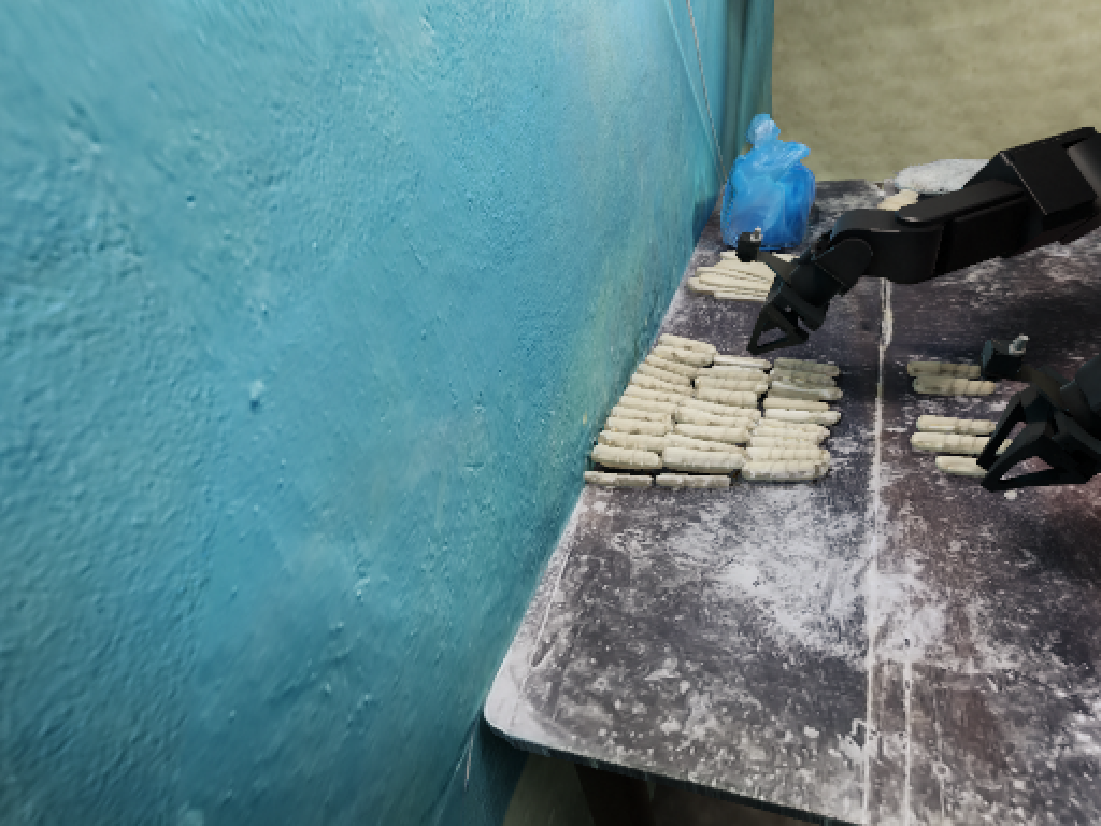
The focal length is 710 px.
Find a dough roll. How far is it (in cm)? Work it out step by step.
Position in the image: (689, 459)
Edges: (660, 456), (745, 463)
Size in pixels = sqrt((745 - 660)^2 + (463 - 456)^2) = 85 px
Physical size: about 10.0 cm
Depth = focal length * physical size / size in pixels = 710 * 10.0 / 85 = 83.5 cm
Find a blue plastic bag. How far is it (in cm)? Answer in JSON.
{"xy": [785, 186], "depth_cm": 126.2}
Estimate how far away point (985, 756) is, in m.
0.549
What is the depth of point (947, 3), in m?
1.966
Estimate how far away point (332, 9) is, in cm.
41.6
